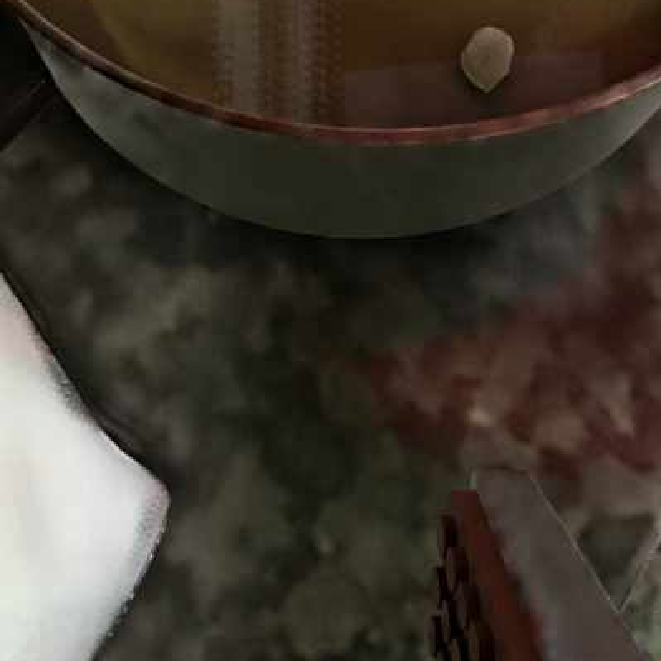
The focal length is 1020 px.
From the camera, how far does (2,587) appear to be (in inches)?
8.36

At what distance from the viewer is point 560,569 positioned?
7.2 cm

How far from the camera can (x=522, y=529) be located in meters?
0.08

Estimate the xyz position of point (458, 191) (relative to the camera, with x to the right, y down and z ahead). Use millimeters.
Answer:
(27, -30, 218)

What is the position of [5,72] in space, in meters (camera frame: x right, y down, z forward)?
(-0.064, -0.051, 0.195)

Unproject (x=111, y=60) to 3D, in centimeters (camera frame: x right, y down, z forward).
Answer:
(-4.9, -6.0, 22.2)

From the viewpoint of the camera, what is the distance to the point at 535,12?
228 millimetres

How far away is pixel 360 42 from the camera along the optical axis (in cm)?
22.5

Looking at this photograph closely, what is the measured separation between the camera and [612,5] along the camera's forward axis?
0.23 meters

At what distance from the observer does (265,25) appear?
226 mm

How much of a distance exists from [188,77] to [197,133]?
0.03 metres

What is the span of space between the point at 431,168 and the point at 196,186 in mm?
61

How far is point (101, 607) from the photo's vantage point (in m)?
0.22

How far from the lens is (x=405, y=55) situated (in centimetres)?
22.5
